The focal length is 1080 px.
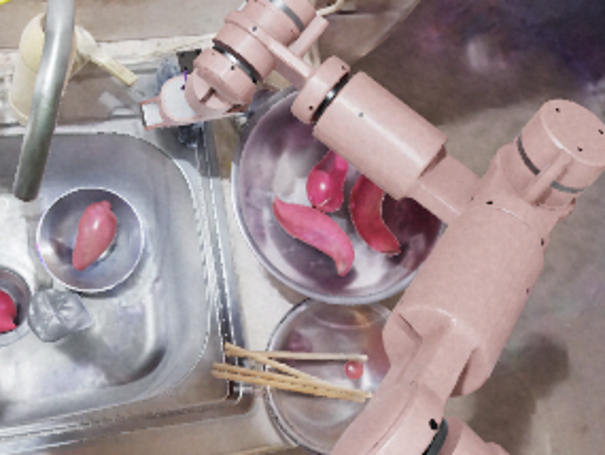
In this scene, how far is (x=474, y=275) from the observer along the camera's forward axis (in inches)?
27.76

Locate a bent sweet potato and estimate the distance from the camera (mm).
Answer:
(368, 226), 1226 mm

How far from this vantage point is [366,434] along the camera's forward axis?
615 mm

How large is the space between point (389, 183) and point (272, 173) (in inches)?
14.87

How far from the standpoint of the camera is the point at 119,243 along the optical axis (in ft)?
4.512

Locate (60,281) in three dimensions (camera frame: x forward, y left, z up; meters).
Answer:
(1.309, 0.292, -0.065)

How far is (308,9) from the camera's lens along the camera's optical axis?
89.2cm

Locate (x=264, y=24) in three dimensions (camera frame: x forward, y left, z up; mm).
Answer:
(882, 32, 167)

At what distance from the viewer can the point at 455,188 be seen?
882mm

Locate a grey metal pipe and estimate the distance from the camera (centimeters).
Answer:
(58,43), 80.9 centimeters

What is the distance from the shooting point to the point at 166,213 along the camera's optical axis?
4.438 feet

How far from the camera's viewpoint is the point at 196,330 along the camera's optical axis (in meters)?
1.275

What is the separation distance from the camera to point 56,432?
115.5cm
